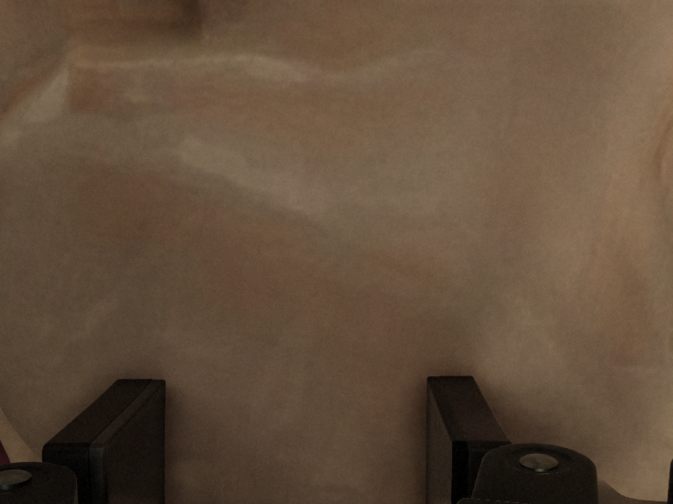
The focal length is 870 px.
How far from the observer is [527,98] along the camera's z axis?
0.475 feet

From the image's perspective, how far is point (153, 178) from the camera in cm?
12.9

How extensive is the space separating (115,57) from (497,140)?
6.3 cm

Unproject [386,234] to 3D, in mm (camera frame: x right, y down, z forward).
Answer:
(7, -3, 129)

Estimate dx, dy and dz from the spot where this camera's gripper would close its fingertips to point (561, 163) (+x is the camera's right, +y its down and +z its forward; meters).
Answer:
(0.043, -0.043, 0.009)

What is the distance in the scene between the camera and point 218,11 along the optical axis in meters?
0.14

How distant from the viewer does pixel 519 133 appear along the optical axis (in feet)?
0.46

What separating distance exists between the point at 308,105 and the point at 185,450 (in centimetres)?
5.5

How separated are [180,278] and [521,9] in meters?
0.07

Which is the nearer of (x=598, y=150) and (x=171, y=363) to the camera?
(x=171, y=363)

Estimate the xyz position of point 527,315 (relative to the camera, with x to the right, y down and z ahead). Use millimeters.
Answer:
(29, 10, 131)

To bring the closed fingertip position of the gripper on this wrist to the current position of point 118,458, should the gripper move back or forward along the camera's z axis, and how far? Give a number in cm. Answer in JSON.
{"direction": "back", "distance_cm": 3.5}

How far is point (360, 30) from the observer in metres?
0.14

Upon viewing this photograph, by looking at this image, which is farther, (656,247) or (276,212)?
(656,247)

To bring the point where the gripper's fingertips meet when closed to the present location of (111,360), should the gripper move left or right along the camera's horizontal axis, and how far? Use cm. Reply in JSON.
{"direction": "left", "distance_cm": 2.7}

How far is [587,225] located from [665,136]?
0.04 m

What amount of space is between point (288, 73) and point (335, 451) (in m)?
0.06

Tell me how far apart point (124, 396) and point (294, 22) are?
6.3 centimetres

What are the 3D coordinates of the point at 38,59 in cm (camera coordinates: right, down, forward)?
(-5.4, -3.5, 15.7)

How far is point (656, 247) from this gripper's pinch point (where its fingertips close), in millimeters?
72

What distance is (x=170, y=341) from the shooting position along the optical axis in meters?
0.13

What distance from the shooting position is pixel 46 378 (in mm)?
126

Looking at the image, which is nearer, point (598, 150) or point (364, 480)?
point (364, 480)

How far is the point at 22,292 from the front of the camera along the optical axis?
0.419 feet

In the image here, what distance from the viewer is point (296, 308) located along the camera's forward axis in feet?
0.42
